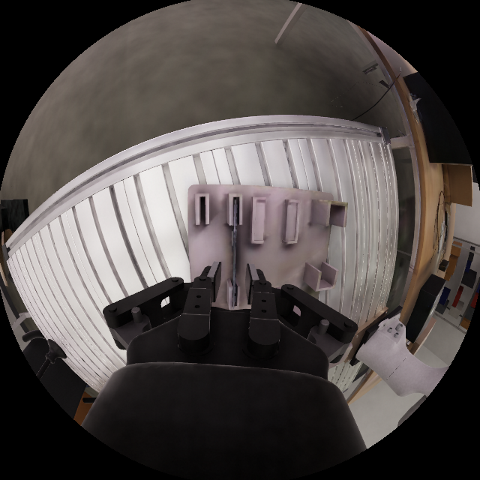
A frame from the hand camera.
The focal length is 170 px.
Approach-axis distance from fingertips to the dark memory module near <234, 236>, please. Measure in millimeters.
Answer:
About 36 millimeters.
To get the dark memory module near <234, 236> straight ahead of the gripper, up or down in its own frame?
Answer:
Up.
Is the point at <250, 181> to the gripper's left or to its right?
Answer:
Right.
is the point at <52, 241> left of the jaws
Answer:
Yes.
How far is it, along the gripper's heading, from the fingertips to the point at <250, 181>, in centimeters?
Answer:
About 7 centimeters.
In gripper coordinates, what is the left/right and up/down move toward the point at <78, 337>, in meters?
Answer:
Left by 0.35 meters, down by 0.19 meters.
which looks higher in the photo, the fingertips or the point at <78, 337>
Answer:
The fingertips.
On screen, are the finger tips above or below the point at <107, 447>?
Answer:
Above.
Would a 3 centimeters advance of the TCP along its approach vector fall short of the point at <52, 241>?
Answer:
No.
